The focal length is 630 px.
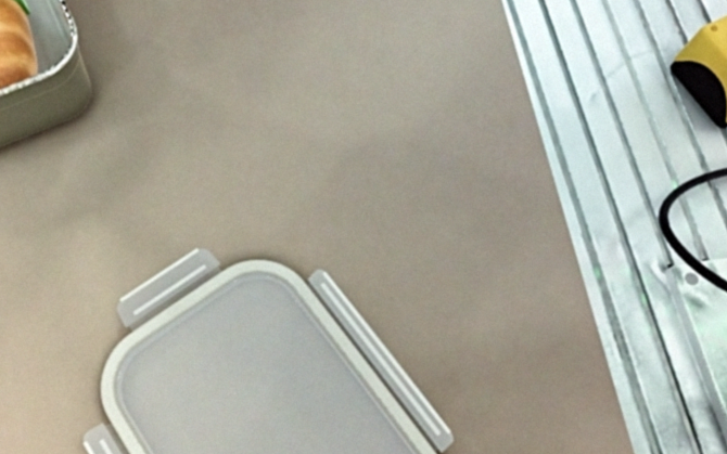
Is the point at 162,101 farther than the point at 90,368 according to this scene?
Yes

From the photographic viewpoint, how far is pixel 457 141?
428 millimetres

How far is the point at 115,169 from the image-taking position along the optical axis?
1.311 ft

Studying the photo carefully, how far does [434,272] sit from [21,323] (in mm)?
250

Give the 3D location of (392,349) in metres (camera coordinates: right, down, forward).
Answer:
(0.016, 0.072, 0.370)

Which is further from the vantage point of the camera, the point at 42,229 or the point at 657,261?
the point at 657,261

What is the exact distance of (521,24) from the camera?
2.054ft

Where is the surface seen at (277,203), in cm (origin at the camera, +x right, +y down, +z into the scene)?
(-5.5, -1.5, 40.0)

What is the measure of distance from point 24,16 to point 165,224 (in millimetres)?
169

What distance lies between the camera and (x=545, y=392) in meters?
0.37

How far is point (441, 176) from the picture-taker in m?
0.42

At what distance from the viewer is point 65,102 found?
15.32 inches

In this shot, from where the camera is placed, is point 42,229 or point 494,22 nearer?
point 42,229

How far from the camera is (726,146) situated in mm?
590

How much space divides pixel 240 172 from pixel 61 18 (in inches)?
7.00

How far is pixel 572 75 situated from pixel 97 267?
1.488ft

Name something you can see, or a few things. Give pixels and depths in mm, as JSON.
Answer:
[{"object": "black cable", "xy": [676, 248], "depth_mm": 480}, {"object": "clear container lid", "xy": [379, 445], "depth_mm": 338}]

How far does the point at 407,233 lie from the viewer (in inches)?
15.72
